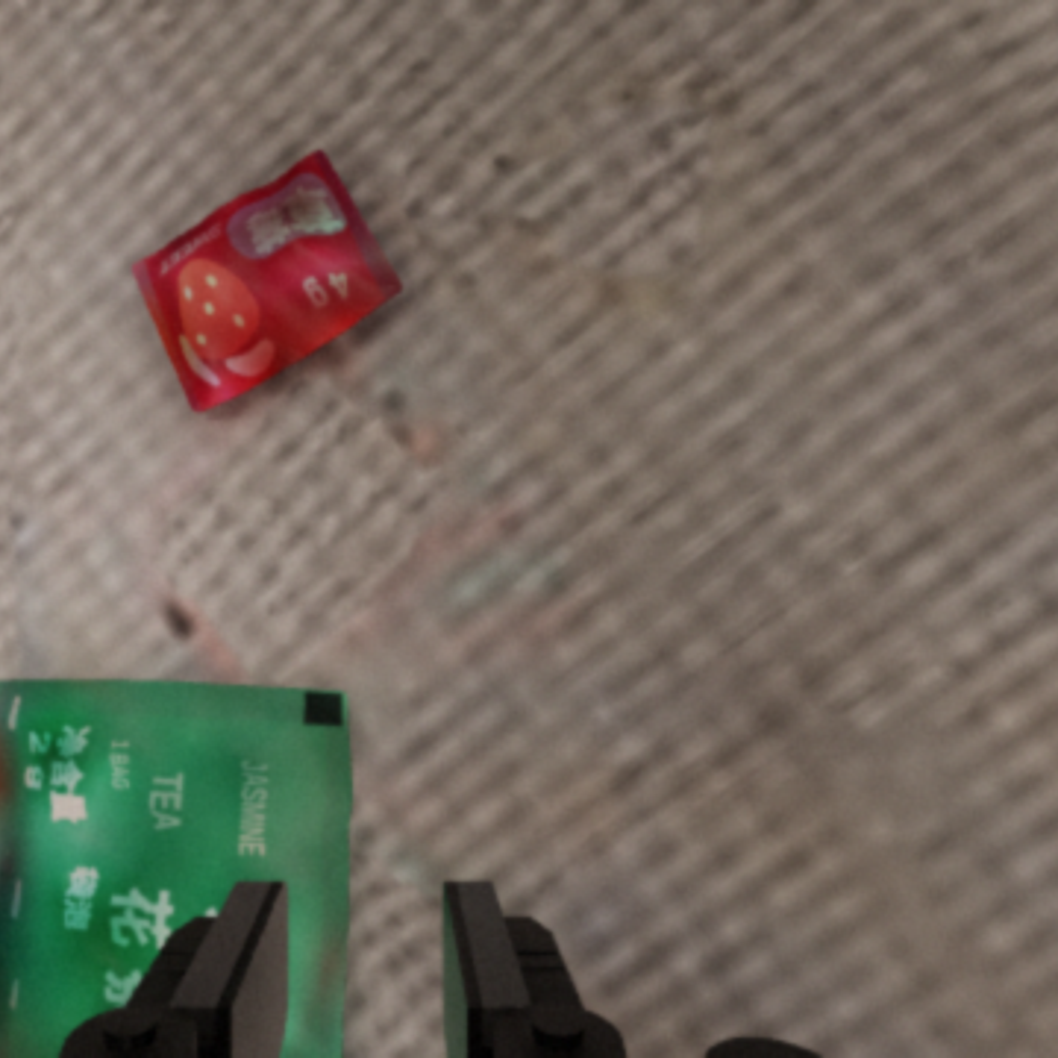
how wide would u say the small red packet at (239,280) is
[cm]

5.5

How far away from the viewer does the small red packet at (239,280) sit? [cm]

20.4

